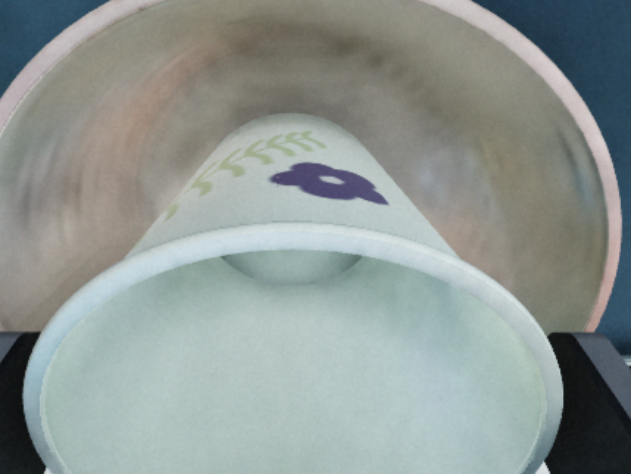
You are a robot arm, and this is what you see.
- Given the point at <514, 52> and the paper cup at <252, 327>, return the one farther from the camera.
- I'd go with the paper cup at <252, 327>.
- So how far away from us is the point at <546, 348> in this picture? (in millimeters)
- About 58mm from the camera.
- Next: the point at <575, 402> or the point at <322, 39>, which is closer to the camera?
- The point at <575, 402>.
